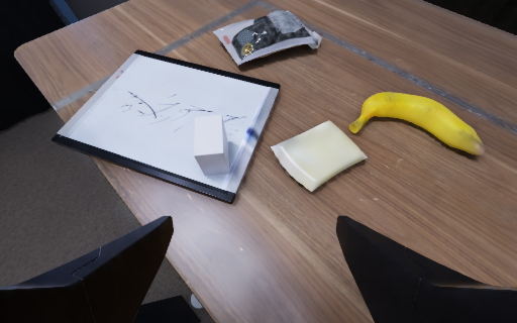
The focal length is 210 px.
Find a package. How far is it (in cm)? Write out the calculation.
Pixel: (283, 27)
Opposite edges: (224, 44), (306, 27)
Apparent size = √((306 − 224)² + (44 − 27)²) = 84 px
Actual size ≈ 15.3 cm
Depth = focal length × actual size ÷ apparent size = 210 × 15.3 ÷ 84 = 38.2 cm
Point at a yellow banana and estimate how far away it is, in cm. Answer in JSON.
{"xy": [450, 133], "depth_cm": 29.3}
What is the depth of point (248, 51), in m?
0.372
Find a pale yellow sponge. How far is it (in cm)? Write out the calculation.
Pixel: (314, 151)
Opposite edges: (306, 131), (333, 176)
Apparent size = √((333 − 306)² + (176 − 131)²) = 52 px
Actual size ≈ 7.2 cm
Depth = focal length × actual size ÷ apparent size = 210 × 7.2 ÷ 52 = 29.1 cm
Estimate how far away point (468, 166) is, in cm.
29.5
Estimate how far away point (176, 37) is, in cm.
43.0
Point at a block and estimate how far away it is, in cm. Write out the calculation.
Pixel: (214, 157)
Opposite edges: (209, 116), (212, 175)
Apparent size = √((212 − 209)² + (175 − 116)²) = 59 px
Actual size ≈ 7.2 cm
Depth = focal length × actual size ÷ apparent size = 210 × 7.2 ÷ 59 = 25.6 cm
